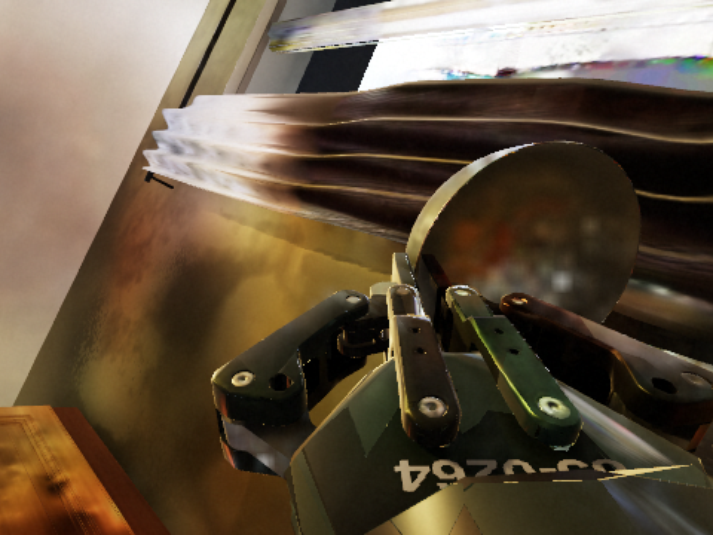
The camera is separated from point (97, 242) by 124 centimetres.
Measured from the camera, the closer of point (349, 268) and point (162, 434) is point (349, 268).
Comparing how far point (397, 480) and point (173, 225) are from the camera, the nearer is point (397, 480).
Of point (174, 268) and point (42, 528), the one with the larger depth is point (174, 268).
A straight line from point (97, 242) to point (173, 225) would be 43 centimetres long.
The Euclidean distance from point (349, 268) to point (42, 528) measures 68 centimetres.
